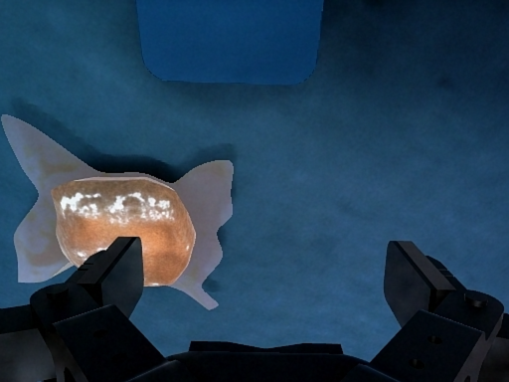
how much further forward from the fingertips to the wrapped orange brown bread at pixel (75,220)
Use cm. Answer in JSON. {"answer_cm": 6.6}
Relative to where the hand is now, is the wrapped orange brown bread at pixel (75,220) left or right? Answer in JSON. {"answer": "left"}
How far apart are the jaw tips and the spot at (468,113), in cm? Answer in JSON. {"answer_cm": 13.5}
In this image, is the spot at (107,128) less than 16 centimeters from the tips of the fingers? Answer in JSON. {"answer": true}
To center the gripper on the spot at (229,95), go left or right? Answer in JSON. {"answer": "left"}
